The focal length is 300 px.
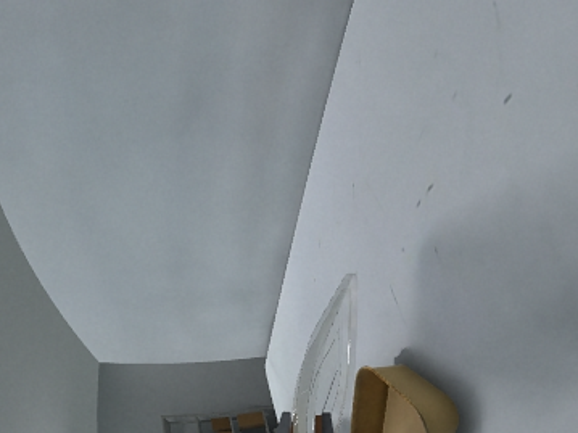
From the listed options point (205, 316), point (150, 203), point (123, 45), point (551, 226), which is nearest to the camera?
point (551, 226)

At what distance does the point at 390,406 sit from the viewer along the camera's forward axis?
0.26m

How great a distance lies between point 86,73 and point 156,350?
782mm

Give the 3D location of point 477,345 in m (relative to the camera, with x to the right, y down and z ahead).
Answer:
(0.130, 0.092, 0.168)

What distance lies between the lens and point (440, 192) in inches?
8.31

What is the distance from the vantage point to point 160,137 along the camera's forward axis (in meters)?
0.41

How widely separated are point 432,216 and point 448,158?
4.9 centimetres

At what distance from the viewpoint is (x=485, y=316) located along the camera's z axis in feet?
0.54

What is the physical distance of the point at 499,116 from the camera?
150 millimetres

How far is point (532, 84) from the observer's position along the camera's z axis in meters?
0.12

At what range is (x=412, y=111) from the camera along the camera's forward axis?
0.24 meters

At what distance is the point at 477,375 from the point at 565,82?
20.1cm

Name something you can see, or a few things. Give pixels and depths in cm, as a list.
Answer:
- clear takeout box lid (314, 377): 9.2 cm

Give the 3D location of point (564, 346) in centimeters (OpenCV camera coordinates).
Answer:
(14.8, 7.3, 10.3)

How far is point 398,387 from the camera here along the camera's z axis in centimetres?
20.6

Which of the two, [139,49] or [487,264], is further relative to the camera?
[139,49]

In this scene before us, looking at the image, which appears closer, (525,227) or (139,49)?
(525,227)

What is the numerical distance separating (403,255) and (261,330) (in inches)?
26.55
